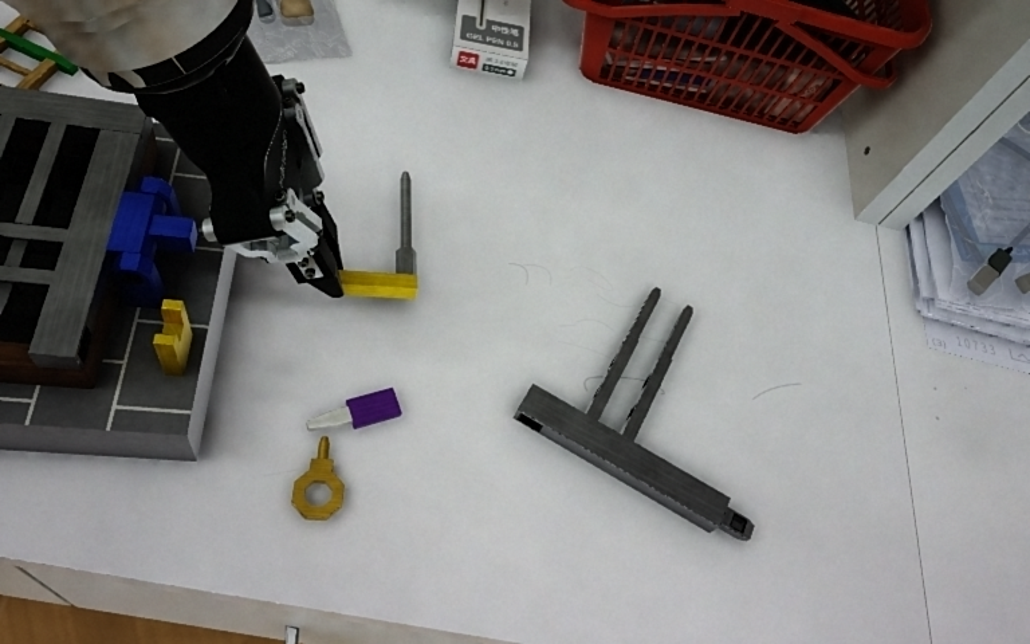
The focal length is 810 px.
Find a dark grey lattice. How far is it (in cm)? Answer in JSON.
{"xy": [59, 117], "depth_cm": 42.3}
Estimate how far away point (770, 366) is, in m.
0.54
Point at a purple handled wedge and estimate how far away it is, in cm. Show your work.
Pixel: (385, 409)
Opposite edges: (307, 426), (398, 401)
Apparent size = √((398 - 307)² + (426 - 401)²) = 94 px
Real size ≈ 5.2 cm
Depth = focal length × real size / apparent size = 810 × 5.2 / 94 = 44.8 cm
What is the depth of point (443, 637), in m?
0.44
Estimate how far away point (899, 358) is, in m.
0.56
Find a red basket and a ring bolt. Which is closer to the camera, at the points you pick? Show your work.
Red basket: at (600, 28), depth ≈ 58.1 cm
Ring bolt: at (321, 467), depth ≈ 43.4 cm
Depths: 43.4 < 58.1
Answer: ring bolt
